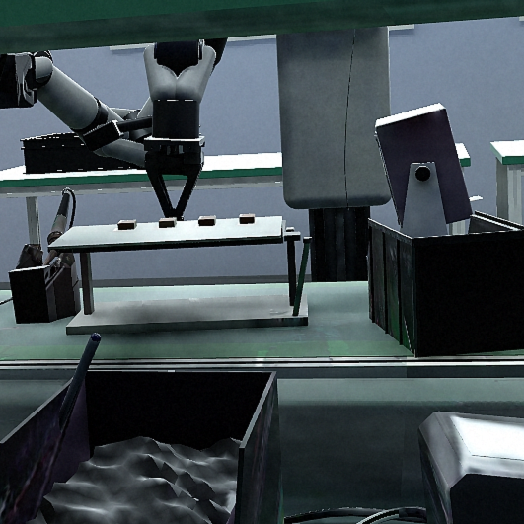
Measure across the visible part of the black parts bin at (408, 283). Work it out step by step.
True size ≈ 12.5 cm
Edge pixels: (450, 235), (459, 354)
Size in pixels = √((459 - 450)² + (354 - 235)²) = 119 px
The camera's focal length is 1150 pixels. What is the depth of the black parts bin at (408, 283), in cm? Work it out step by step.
Depth = focal length × true size / size in pixels = 1150 × 12.5 / 119 = 120.8 cm
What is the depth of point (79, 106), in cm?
175.5
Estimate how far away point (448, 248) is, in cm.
117.0
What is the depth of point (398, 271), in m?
1.233
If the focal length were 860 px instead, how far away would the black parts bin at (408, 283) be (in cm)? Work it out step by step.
Depth = focal length × true size / size in pixels = 860 × 12.5 / 119 = 90.3 cm
